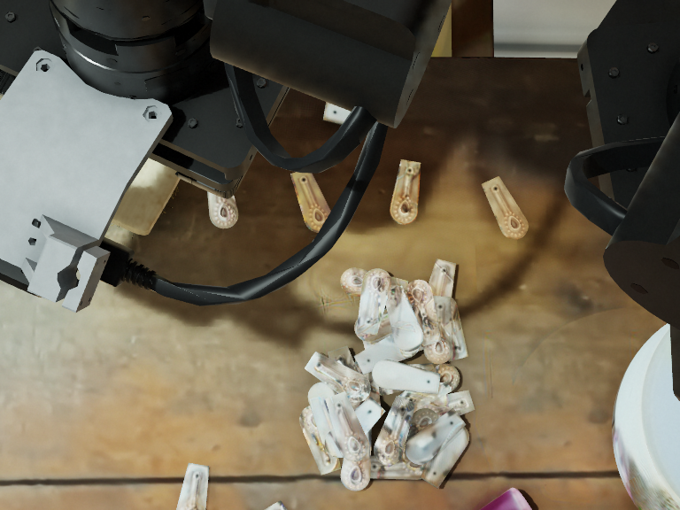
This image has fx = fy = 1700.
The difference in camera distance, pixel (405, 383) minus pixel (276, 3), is 215 mm.
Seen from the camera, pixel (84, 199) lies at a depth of 560 mm.
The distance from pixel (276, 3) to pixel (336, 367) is 244 mm.
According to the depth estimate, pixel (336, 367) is 685 mm from the camera.
